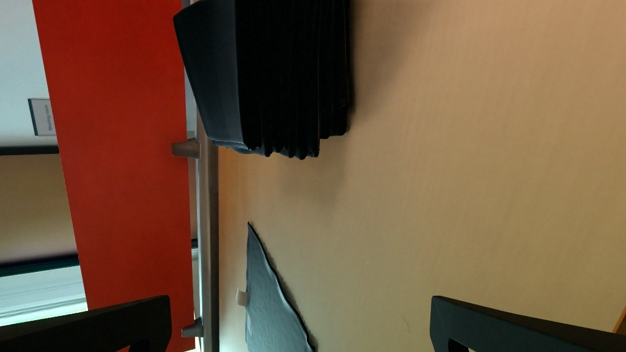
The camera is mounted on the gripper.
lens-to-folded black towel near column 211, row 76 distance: 36.1cm
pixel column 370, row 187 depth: 29.2cm
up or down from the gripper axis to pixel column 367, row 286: down
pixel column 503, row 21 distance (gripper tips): 17.1cm
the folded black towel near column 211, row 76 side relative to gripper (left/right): left
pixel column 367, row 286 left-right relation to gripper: right
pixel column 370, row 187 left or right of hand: right
